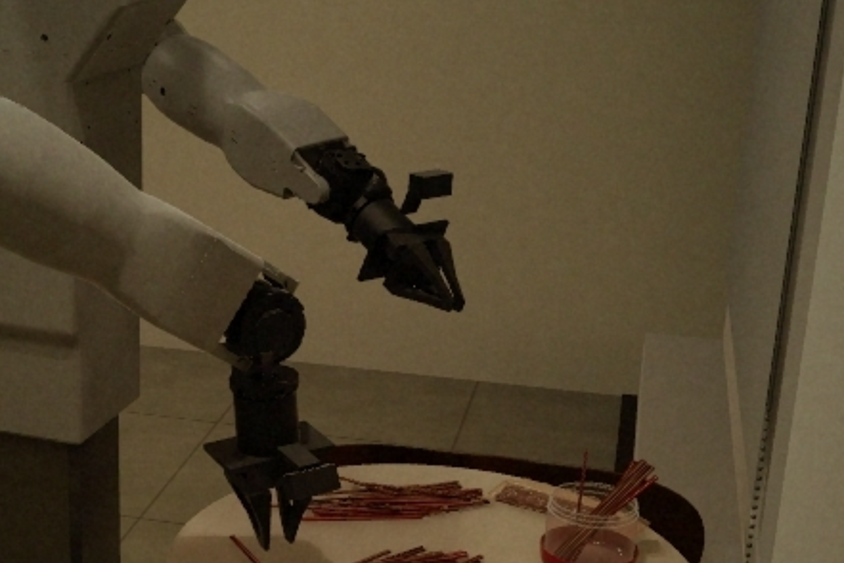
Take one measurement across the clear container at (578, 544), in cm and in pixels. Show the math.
Real size ≈ 8.4 cm
Edge pixels: (544, 533), (636, 533)
Size in the image = 636 - 544 = 92 px
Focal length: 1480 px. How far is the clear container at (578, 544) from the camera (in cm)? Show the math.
Distance = focal length · real size / size in the image = 1480 · 8.4 / 92 = 135.1 cm
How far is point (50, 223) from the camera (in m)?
1.133
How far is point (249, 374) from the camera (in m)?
1.318
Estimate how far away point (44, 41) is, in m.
1.454
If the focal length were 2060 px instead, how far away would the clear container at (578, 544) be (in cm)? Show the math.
Distance = focal length · real size / size in the image = 2060 · 8.4 / 92 = 188.1 cm
